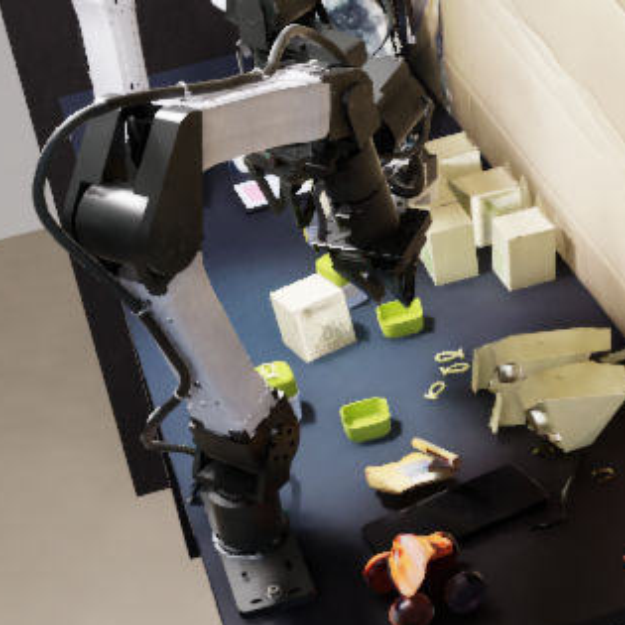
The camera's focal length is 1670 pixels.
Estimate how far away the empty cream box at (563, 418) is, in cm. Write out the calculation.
True span ~ 8.1 cm
Endpoints: (554, 369), (570, 449)
Span in pixels = sqrt((570 - 554)**2 + (449 - 369)**2) = 82 px
Depth = focal length * true span / span in pixels = 1670 * 8.1 / 82 = 165.0 cm
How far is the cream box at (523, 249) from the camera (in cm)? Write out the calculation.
True span ~ 8.4 cm
Endpoints: (523, 210), (523, 287)
Span in pixels = 287 - 210 = 77 px
Depth = focal length * true span / span in pixels = 1670 * 8.4 / 77 = 182.2 cm
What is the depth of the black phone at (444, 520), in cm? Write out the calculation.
True span ~ 16.7 cm
Endpoints: (372, 551), (535, 482)
Span in pixels = sqrt((535 - 372)**2 + (551 - 482)**2) = 177 px
Depth = focal length * true span / span in pixels = 1670 * 16.7 / 177 = 157.6 cm
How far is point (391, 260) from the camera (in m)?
1.56
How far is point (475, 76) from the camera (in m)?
2.05
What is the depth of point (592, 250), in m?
1.75
